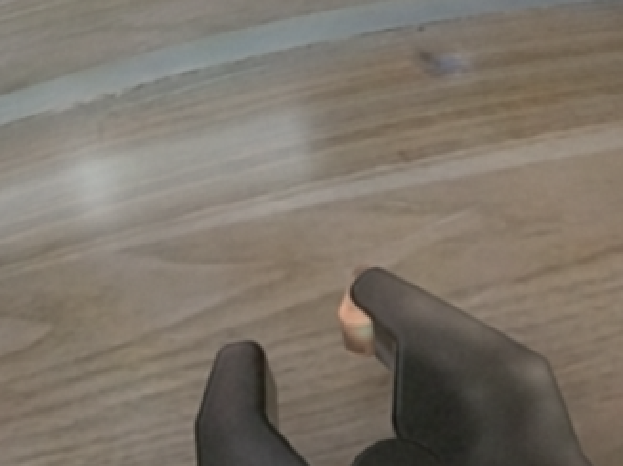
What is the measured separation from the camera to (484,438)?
111 mm

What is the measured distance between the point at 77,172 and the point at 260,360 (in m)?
0.143

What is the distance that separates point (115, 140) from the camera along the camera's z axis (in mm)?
250

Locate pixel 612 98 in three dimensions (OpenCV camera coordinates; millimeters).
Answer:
(102, -49, 237)

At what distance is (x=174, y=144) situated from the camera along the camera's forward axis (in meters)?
0.245

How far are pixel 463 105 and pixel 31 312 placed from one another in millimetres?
153

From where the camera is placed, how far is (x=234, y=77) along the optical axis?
261mm

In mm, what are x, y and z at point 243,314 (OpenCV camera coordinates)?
(-19, 22, 203)

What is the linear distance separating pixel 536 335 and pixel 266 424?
97 millimetres

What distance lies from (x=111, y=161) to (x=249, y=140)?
48 mm

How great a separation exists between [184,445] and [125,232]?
0.244 feet

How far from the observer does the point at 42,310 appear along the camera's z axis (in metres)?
0.212

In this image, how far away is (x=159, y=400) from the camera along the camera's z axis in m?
0.191

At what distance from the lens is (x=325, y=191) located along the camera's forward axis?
0.225m

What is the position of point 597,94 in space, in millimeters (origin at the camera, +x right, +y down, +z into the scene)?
(97, -50, 238)

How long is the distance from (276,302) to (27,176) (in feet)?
0.352

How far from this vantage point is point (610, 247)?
201mm

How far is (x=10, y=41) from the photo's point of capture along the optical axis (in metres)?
0.297
